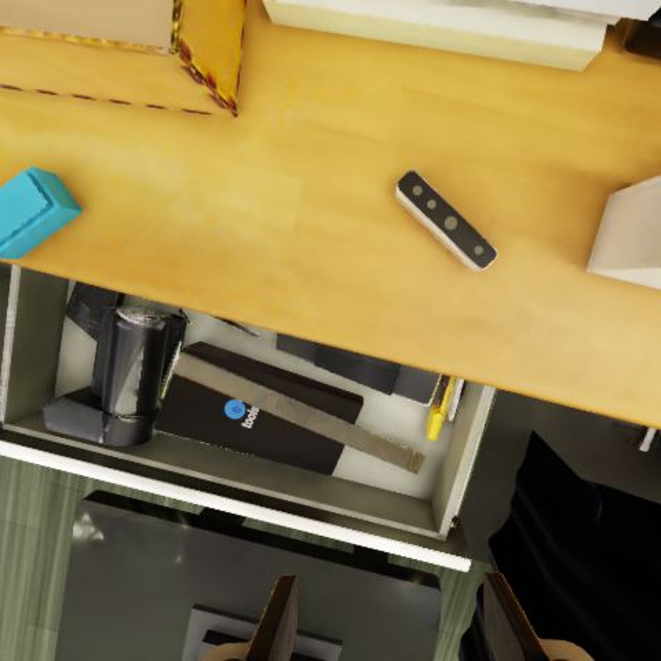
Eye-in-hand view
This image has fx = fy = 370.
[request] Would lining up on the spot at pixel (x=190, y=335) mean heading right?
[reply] No.
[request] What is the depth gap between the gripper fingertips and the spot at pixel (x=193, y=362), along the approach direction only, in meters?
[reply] Along the tool axis, the spot at pixel (x=193, y=362) sits beyond the tool tip by 0.263 meters.
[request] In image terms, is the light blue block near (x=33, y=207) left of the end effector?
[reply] Yes.
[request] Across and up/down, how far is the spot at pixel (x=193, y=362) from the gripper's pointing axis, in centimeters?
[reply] The sideways and vertical offset from the gripper's axis to the spot at pixel (x=193, y=362) is 20.6 centimeters left and 7.1 centimeters up.
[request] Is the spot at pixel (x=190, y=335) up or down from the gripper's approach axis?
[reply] For pointing at the spot at pixel (x=190, y=335), the required vertical shift in the gripper's own frame is up.
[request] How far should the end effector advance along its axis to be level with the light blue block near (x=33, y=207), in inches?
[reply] In the gripper's forward direction, the gap from the tips to the light blue block near (x=33, y=207) measures 4.0 inches.
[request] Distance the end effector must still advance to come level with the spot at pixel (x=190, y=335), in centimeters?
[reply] Along the tool axis, the spot at pixel (x=190, y=335) sits beyond the tool tip by 30.3 centimeters.
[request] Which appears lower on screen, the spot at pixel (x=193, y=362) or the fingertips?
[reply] In the image, the fingertips appear lower than the spot at pixel (x=193, y=362).
